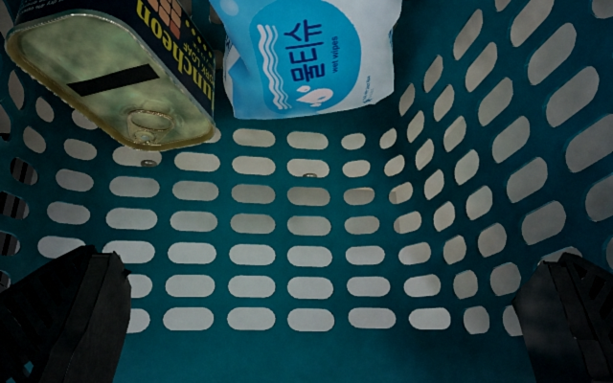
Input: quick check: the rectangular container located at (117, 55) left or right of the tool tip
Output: left
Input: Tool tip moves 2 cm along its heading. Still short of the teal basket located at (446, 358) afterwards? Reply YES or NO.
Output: YES
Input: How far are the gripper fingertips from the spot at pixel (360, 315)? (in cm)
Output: 30.3 cm
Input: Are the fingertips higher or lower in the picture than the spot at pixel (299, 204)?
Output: lower
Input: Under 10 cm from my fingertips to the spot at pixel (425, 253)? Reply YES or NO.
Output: NO
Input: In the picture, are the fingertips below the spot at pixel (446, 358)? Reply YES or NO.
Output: NO
